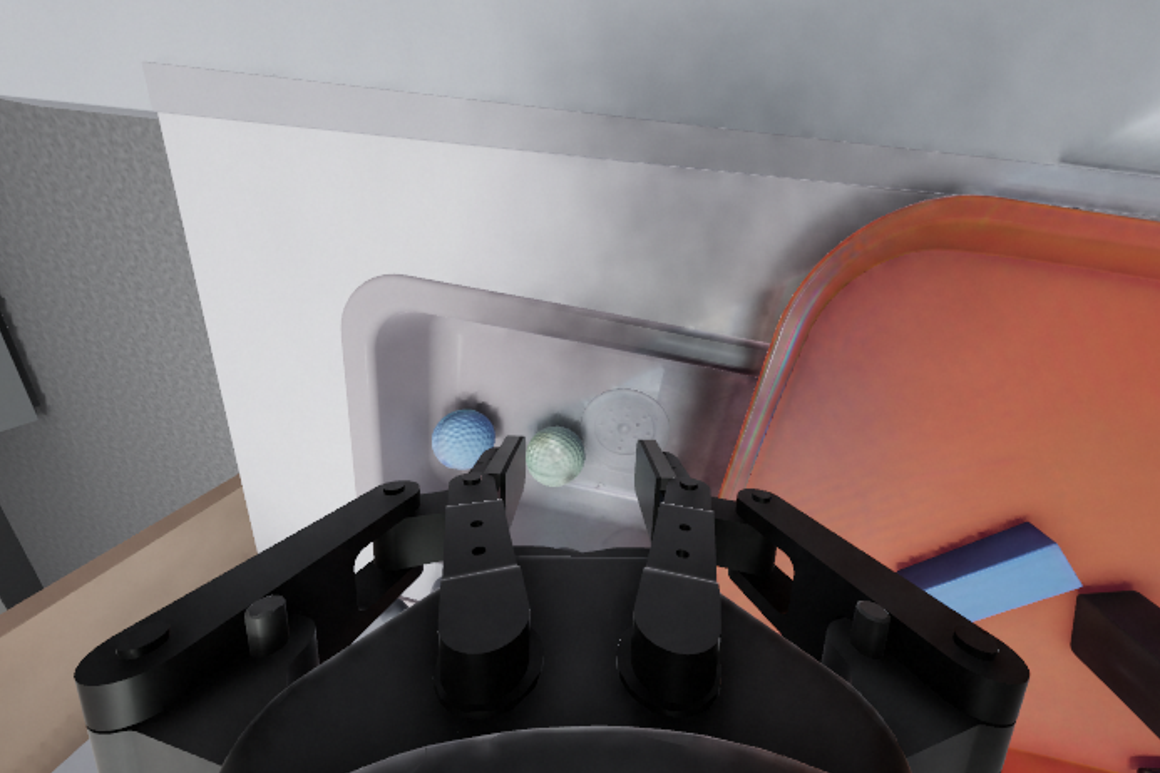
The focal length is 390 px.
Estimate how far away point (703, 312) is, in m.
0.173
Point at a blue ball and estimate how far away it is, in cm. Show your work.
Location: (451, 435)
Edge pixels: (440, 460), (483, 416)
Apparent span = √((483 − 440)² + (460 − 416)²) = 62 px
Real span ≈ 3.8 cm
Depth = focal length × real span / apparent span = 390 × 3.8 / 62 = 23.9 cm
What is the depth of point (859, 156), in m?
0.144
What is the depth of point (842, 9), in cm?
13.5
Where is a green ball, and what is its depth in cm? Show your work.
Location: (554, 467)
Edge pixels: (555, 426), (555, 486)
Apparent span = 486 − 426 = 60 px
Real span ≈ 3.8 cm
Depth = focal length × real span / apparent span = 390 × 3.8 / 60 = 24.7 cm
